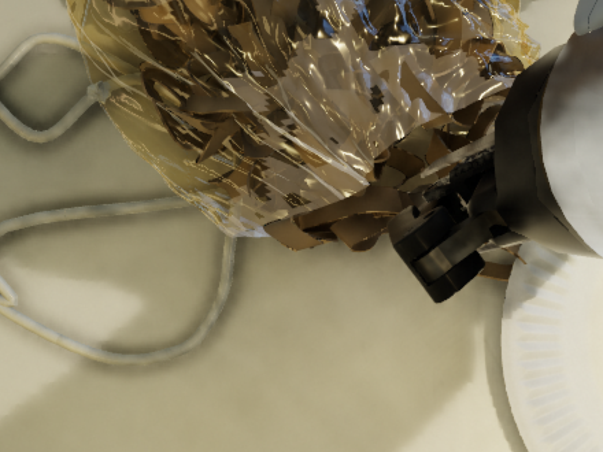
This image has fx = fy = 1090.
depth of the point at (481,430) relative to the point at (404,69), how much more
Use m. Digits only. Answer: 0.068
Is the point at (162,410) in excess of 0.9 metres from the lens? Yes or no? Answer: no
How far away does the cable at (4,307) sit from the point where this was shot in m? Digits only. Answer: 0.500
